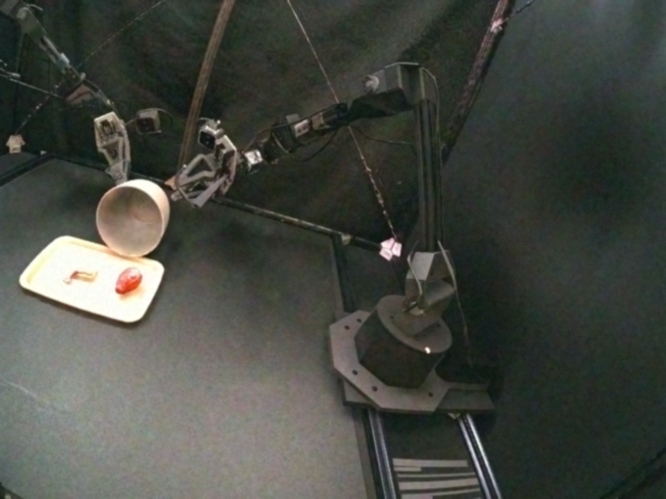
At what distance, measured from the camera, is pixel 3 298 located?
0.287 metres

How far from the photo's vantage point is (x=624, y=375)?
229 millimetres

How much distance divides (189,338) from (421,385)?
0.332m

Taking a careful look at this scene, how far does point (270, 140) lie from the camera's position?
610mm

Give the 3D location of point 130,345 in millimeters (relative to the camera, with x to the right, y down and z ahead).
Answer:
(-262, 124, 351)

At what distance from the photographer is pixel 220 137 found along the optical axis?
1.956 feet

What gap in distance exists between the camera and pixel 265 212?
31.09 inches

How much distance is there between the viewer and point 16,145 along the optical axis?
590 millimetres

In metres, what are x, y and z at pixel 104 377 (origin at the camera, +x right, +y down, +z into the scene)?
(-0.269, 0.151, 0.295)

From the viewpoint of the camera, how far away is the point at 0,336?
24.6 centimetres

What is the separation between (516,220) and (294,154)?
0.510 m

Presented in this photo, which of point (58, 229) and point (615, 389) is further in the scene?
point (58, 229)

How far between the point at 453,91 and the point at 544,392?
676 millimetres

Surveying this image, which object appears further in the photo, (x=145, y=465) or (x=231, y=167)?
(x=231, y=167)

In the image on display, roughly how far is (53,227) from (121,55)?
44.4cm

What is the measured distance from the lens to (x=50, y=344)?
0.286m

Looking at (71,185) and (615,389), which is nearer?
(615,389)
